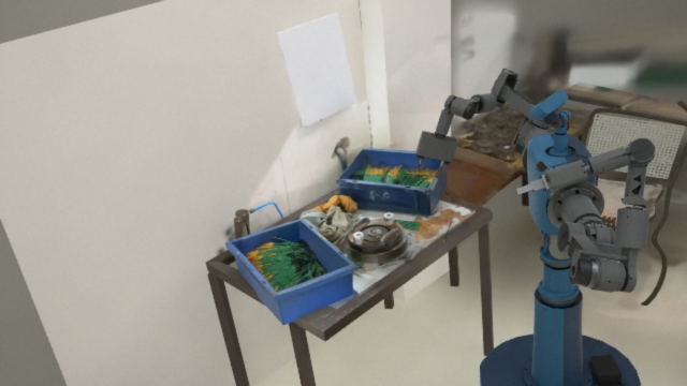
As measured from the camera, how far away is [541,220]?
2.176 meters

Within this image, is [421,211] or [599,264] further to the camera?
[421,211]

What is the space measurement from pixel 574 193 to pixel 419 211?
913mm

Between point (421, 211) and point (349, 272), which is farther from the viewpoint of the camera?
point (421, 211)

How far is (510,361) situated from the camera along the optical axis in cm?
268.6

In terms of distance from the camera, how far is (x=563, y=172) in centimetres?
160.7

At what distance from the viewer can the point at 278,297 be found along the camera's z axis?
222.3 centimetres

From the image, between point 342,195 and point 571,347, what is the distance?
1.066m

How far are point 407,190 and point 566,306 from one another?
77.4 cm

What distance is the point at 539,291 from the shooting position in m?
2.401

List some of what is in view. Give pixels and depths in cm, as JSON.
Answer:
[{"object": "orange cloth", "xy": [346, 204], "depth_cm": 286.8}, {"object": "blue crate", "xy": [295, 297], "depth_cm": 228.2}]

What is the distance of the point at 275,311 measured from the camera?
2.330 metres

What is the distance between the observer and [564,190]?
2.023m

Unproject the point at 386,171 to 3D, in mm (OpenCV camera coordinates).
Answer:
(192, -97, 3058)

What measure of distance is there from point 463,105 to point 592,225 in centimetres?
75.8

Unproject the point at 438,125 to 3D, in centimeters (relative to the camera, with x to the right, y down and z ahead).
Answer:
(35.0, -24.7, 254.6)

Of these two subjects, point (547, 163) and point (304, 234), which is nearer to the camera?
point (547, 163)

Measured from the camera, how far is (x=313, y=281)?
2.278 m
